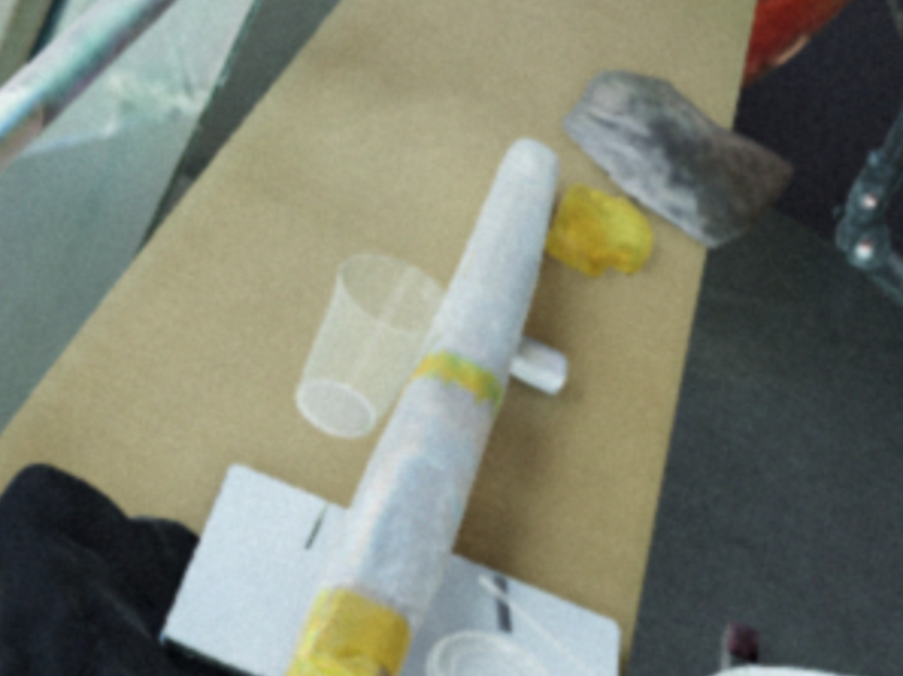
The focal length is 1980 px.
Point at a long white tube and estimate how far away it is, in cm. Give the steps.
Position in the image: (407, 489)
Endpoints: (387, 426), (478, 465)
Size in pixels = sqrt((478 - 387)^2 + (465 - 426)^2) = 99 px
Physical size: about 7.0 cm
Distance = focal length * physical size / size in pixels = 1980 * 7.0 / 99 = 140.0 cm
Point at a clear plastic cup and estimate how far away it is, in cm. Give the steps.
Position in the image: (343, 362)
Endpoints: (345, 439), (407, 264)
Size in pixels = sqrt((407 - 345)^2 + (439 - 264)^2) = 186 px
Physical size: about 13.8 cm
Distance = focal length * physical size / size in pixels = 1980 * 13.8 / 186 = 146.9 cm
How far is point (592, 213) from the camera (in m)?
1.909
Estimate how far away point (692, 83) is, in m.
2.385
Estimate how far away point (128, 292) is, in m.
1.498
